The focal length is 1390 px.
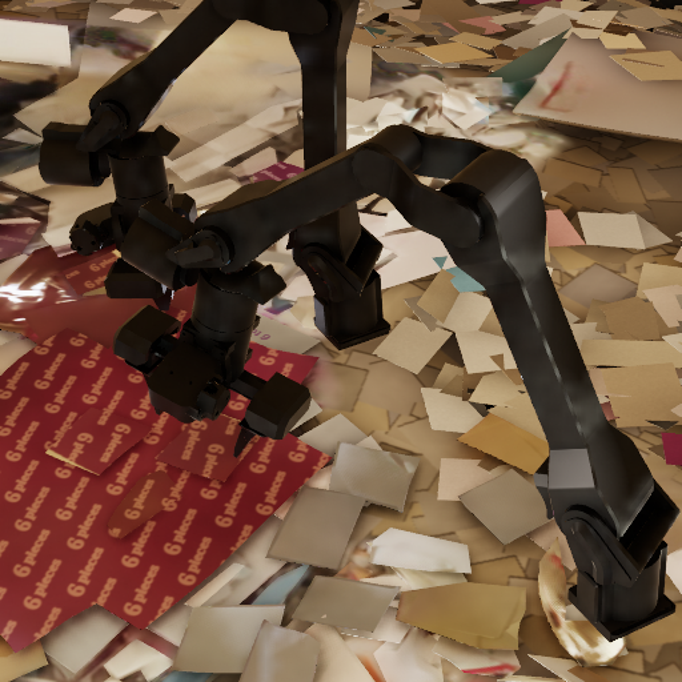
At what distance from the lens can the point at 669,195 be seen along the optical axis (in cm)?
186.2

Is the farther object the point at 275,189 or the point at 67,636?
the point at 67,636

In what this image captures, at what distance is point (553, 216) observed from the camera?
177.3 cm

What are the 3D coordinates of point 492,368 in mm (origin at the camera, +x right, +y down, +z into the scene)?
(167, 30, 1533)

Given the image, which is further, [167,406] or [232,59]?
[232,59]

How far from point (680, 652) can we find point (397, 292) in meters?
0.59

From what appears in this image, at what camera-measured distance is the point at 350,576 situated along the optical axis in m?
1.29

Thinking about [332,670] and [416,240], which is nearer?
[332,670]

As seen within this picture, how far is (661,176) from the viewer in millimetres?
1901

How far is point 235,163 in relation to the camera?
6.517 feet

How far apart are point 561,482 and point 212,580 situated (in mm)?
387

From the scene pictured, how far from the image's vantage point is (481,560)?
1.30 meters

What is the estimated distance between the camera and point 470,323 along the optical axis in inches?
63.01

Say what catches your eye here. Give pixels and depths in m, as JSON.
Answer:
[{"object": "dark red printed sheet", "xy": [55, 521], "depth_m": 1.357}, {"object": "white card scrap", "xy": [433, 557], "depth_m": 1.293}, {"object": "curled scrap", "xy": [581, 645], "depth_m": 1.193}]

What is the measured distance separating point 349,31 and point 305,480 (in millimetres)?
439

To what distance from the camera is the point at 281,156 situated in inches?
78.27

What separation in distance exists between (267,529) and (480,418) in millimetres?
267

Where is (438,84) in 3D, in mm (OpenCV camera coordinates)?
(148, -387, 2091)
